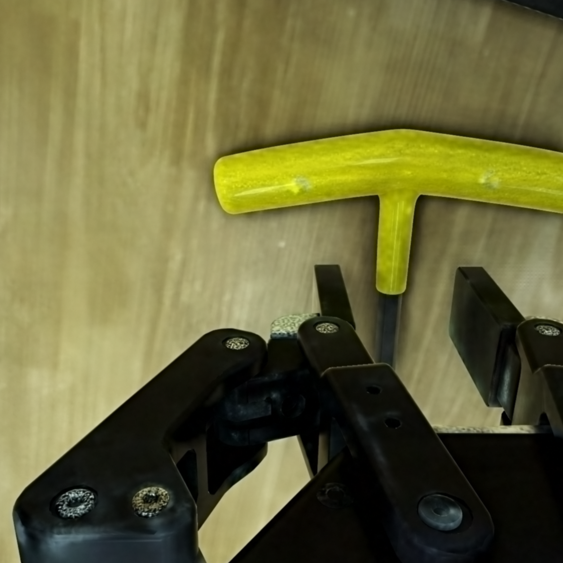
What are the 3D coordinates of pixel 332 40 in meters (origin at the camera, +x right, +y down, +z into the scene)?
(0.014, -0.066, 0.171)

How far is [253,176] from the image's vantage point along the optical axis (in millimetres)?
170

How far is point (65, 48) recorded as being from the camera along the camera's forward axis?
0.566ft

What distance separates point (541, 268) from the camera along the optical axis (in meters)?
0.198

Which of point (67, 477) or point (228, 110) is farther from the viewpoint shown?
point (228, 110)

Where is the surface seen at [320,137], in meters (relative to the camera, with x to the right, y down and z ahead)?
(0.011, -0.042, 0.182)

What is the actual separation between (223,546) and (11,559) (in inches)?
3.34

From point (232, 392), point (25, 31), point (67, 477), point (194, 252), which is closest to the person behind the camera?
point (67, 477)

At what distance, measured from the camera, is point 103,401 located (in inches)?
8.62

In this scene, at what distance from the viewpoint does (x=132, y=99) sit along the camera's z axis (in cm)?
17.8

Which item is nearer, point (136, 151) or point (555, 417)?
point (555, 417)

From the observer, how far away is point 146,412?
0.100 meters

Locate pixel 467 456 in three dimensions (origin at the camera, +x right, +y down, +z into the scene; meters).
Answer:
(0.028, 0.027, 0.096)

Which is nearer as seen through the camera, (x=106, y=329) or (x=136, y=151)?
(x=136, y=151)

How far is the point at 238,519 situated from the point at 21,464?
3.28 inches

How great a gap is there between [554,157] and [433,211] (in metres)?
0.037

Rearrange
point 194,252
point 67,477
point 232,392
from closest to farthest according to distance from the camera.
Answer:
point 67,477 → point 232,392 → point 194,252

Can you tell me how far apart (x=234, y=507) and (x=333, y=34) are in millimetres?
170

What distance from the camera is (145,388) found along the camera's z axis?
107mm

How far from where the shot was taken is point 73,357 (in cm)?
21.2

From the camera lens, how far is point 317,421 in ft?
0.433

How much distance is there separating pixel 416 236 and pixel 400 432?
0.114 meters

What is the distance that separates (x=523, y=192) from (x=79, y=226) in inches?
5.14
